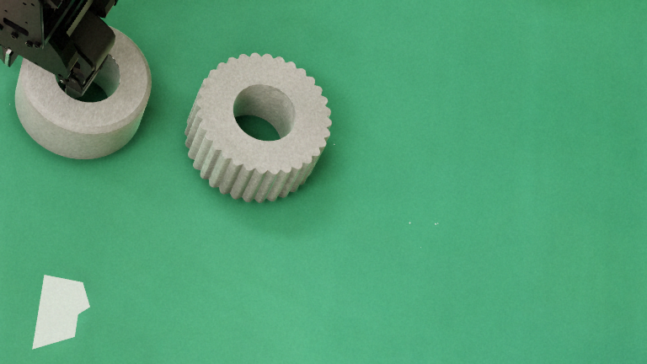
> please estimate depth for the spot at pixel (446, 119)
~1.57 m.
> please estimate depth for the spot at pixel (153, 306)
~1.42 m.
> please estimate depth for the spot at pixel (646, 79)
~1.64 m.
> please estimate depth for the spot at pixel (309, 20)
~1.58 m.
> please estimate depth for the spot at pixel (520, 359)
~1.48 m.
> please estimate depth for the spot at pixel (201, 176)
~1.48 m.
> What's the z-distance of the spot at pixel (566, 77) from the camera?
~1.62 m.
